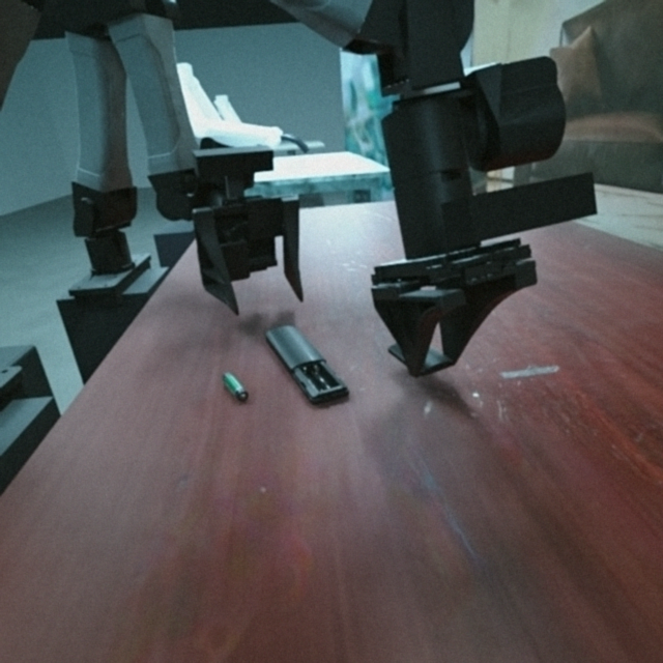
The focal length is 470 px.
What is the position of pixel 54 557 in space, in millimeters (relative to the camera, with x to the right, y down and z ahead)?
(-162, 132, 273)

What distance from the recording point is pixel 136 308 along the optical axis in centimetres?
73.8

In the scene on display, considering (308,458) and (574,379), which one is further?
(574,379)

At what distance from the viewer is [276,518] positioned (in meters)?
0.289

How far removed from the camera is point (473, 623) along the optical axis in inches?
8.72

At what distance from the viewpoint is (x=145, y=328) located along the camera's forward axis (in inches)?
23.07

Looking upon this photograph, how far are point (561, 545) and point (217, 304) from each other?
512mm

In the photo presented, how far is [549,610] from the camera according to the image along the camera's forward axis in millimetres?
225

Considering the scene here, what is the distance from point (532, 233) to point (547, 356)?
52.2 centimetres

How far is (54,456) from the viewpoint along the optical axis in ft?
1.184

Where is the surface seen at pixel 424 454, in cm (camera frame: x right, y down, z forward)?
(6.6, 8.8, 33.4)

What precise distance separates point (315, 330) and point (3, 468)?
318 millimetres

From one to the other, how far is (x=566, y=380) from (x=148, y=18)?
2.031 ft

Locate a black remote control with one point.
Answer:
(306, 375)

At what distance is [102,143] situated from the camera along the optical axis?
2.153 feet

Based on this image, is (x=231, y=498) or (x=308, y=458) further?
(x=308, y=458)

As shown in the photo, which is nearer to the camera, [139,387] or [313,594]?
[313,594]

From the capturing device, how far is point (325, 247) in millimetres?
907
